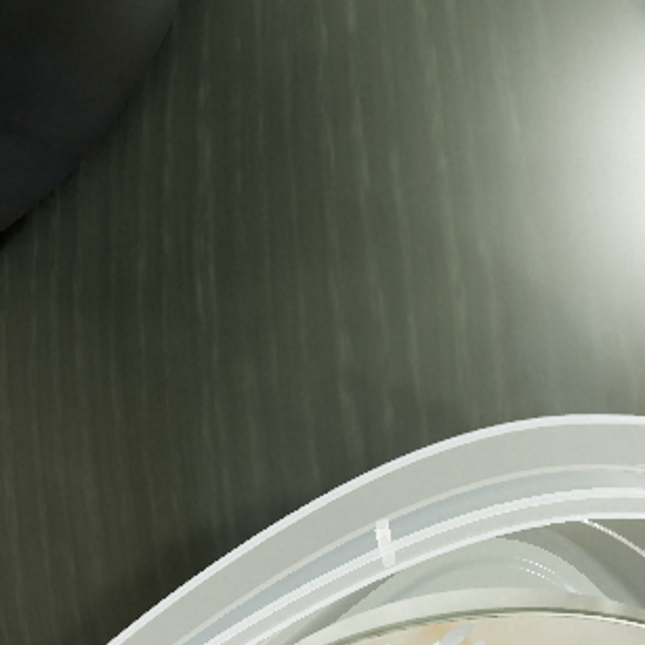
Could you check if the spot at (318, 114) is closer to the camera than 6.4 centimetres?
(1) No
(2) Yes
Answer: (1) No
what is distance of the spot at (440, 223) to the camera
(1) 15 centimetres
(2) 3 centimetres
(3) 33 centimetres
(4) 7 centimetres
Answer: (1) 15 centimetres
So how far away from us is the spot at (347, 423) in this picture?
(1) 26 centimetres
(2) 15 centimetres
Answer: (2) 15 centimetres
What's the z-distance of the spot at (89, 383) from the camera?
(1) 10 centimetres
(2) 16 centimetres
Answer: (2) 16 centimetres
